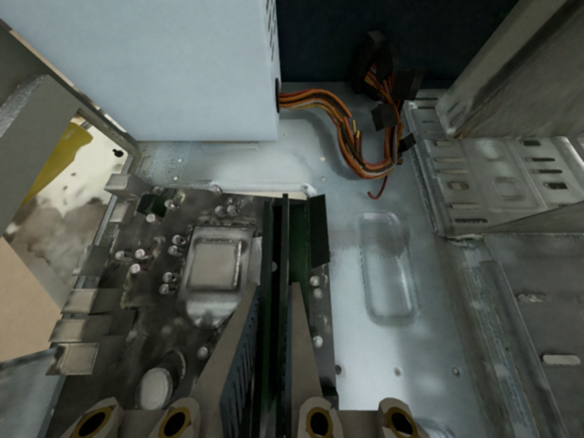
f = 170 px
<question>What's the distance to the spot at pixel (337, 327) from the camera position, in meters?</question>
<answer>0.113 meters.</answer>
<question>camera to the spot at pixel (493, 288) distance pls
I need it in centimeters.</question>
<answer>9.5 centimeters.</answer>
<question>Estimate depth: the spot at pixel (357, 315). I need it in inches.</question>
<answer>It's roughly 4.5 inches from the lens.</answer>
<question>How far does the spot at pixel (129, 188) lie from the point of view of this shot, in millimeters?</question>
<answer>I'd say 125 millimeters.</answer>
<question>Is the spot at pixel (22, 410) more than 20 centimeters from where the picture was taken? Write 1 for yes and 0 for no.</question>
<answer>0</answer>
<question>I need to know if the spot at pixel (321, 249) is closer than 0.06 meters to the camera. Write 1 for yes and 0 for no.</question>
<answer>0</answer>
